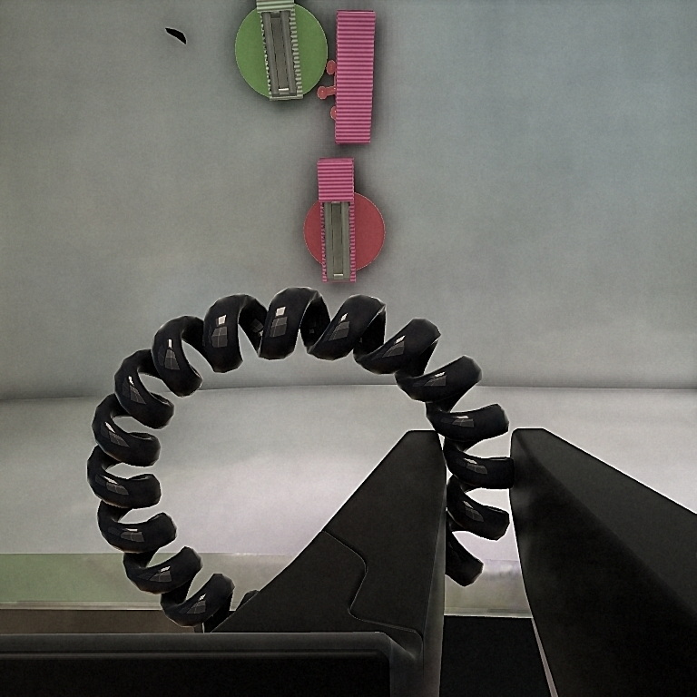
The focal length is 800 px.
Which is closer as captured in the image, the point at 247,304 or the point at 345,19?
the point at 247,304

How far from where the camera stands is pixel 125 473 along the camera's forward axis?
218mm

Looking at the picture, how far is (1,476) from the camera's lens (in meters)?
0.222

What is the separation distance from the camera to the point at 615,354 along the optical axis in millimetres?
250

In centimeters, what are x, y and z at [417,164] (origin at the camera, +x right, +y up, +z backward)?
(2.0, 5.3, -23.3)

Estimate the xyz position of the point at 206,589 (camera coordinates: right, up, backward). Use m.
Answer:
(-0.019, -0.032, -0.108)

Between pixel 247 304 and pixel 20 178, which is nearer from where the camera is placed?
pixel 247 304

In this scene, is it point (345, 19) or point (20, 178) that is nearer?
point (345, 19)

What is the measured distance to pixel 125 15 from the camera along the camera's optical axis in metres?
0.225

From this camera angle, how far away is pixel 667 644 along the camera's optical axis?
0.200 ft

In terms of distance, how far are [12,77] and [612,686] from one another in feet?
0.753

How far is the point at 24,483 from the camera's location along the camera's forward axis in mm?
217

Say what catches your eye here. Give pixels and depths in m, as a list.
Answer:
- black coil hair tie [282, 327]: 0.094 m
- green hair clip [282, 40]: 0.217 m
- pink hair clip [358, 122]: 0.225 m

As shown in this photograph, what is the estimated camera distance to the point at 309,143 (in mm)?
235

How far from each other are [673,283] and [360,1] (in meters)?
0.122

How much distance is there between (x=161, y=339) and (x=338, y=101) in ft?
0.470

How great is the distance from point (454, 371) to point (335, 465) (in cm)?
12.1

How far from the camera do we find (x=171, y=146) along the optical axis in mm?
238
